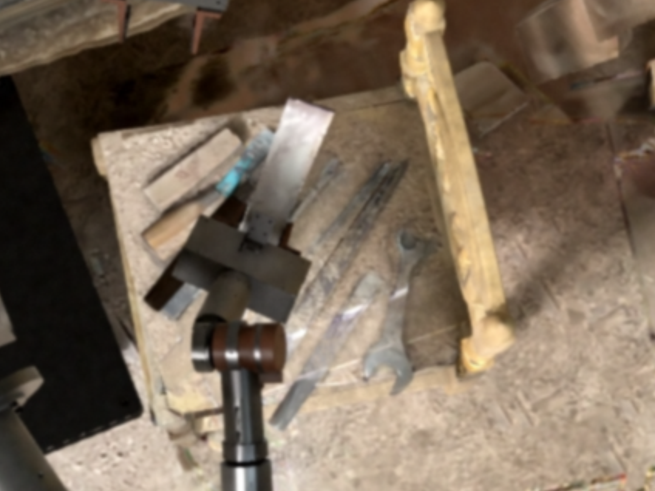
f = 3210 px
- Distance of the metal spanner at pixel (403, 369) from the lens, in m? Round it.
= 4.0
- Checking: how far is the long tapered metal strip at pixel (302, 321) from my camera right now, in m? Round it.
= 4.0
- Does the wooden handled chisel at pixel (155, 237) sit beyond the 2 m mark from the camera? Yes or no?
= yes
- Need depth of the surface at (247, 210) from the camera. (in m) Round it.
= 3.8
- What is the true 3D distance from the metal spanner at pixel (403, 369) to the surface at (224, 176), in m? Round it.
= 0.3
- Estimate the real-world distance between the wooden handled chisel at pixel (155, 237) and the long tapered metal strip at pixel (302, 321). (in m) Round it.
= 0.2
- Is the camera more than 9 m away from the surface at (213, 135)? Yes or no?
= no
